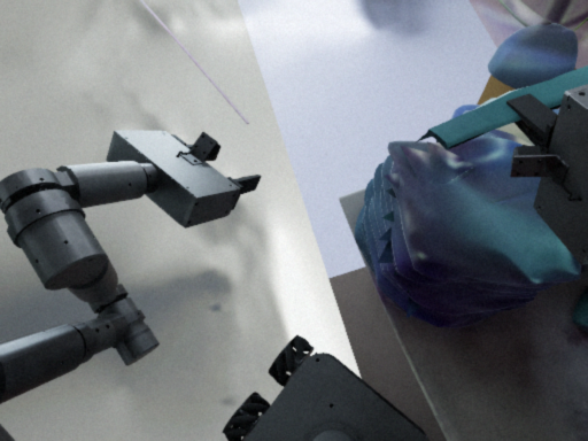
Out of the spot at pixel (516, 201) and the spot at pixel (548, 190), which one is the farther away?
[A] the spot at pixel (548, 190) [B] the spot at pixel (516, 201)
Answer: [B]
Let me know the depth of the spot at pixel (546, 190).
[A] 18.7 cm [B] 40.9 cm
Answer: [B]
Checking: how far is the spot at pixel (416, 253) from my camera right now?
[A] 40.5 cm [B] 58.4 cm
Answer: [B]
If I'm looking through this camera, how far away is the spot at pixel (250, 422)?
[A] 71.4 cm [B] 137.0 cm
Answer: [B]
